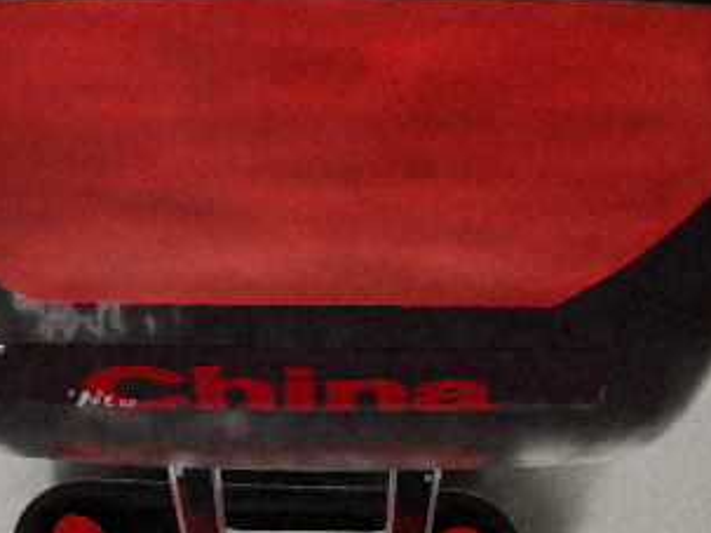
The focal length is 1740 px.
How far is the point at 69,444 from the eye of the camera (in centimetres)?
10.4

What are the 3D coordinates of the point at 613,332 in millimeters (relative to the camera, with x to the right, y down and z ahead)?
(13, 3, 89)

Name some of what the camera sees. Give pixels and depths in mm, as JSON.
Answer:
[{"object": "short buckle extender", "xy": [151, 165], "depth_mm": 83}]

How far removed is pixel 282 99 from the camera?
0.271 ft

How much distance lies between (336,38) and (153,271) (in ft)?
0.047

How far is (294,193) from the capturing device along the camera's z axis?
83 millimetres

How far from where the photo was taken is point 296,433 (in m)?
0.100

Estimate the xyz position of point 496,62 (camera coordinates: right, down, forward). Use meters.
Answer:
(0.007, -0.010, 0.083)

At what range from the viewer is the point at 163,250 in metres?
0.084

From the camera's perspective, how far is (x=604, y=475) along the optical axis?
18.3 centimetres

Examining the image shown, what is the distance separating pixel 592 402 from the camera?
9.6cm

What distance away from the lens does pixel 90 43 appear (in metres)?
0.082
